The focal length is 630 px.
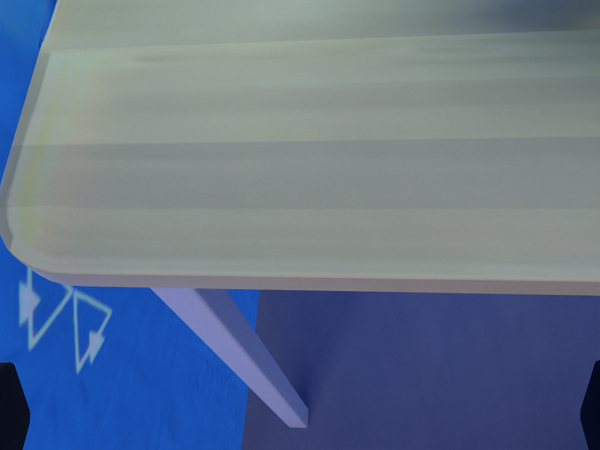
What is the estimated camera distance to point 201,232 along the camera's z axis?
0.30 meters

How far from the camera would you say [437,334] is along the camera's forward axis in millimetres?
1004

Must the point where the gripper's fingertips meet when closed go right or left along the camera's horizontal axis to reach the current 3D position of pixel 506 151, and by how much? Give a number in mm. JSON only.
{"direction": "right", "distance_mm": 97}

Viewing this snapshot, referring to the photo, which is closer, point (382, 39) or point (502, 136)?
point (502, 136)

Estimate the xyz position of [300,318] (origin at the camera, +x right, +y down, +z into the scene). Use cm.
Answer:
(0.1, 15.7, 104.5)

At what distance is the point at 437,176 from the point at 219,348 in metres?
0.31

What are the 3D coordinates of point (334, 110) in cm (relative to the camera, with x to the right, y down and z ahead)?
(1.8, -5.8, 31.8)

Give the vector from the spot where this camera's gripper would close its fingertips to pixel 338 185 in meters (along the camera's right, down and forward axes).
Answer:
(0.018, -0.048, 0.189)

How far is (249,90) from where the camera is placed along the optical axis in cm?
33.1

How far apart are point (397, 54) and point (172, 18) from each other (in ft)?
0.43

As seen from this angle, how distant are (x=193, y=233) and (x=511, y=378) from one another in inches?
31.35

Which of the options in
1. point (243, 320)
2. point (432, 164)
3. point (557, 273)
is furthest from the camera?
point (243, 320)

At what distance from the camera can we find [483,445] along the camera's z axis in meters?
0.93

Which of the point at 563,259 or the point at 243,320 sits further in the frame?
the point at 243,320

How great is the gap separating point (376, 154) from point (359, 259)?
5.6 cm

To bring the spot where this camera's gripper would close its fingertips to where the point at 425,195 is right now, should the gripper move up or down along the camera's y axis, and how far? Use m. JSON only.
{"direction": "up", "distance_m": 0.042}

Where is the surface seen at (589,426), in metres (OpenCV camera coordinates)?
(0.050, 0.035, 0.109)

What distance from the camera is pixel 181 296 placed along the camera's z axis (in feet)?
1.37

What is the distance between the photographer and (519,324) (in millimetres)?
995

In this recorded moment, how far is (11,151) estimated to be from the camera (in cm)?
33.3

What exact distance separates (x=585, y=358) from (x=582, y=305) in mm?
86

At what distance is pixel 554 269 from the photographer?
0.27 meters

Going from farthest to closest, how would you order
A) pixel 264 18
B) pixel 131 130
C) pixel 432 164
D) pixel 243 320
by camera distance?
pixel 243 320, pixel 264 18, pixel 131 130, pixel 432 164

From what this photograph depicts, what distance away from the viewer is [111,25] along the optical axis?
364 millimetres

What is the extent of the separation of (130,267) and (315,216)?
3.56 inches

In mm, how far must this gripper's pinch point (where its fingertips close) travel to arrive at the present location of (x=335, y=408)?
904
